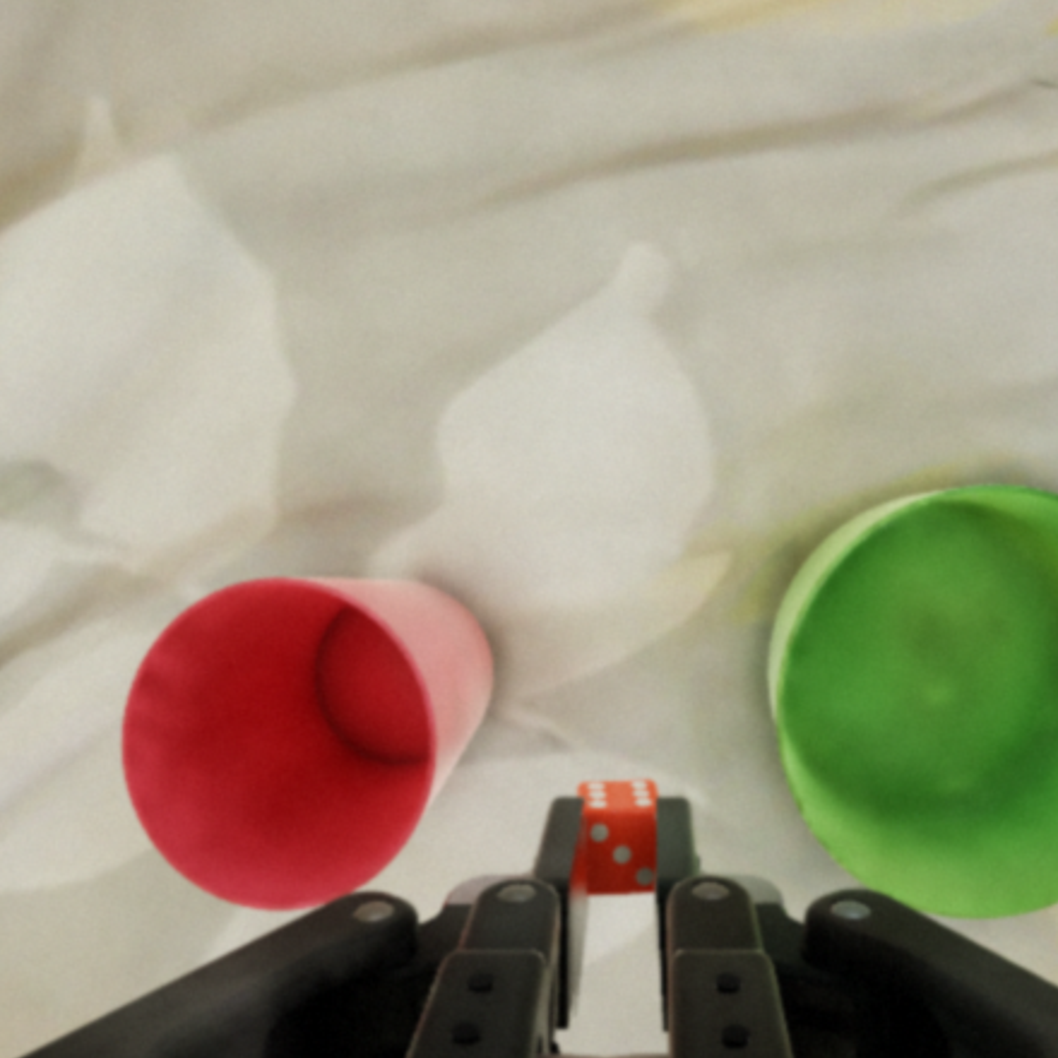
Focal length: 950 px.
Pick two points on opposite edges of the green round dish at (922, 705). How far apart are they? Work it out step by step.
Real size: about 12.1 cm
Edges: (951, 491), (1022, 913)
Apparent size = sqrt((1022 - 951)^2 + (913 - 491)^2) = 428 px
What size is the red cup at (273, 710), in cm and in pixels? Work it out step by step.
Real size: about 8.1 cm
Edges: (156, 638), (427, 806)
Apparent size = sqrt((427 - 156)^2 + (806 - 638)^2) = 319 px
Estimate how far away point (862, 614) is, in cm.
30.2
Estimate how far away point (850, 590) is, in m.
0.301
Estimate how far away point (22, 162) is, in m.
0.303
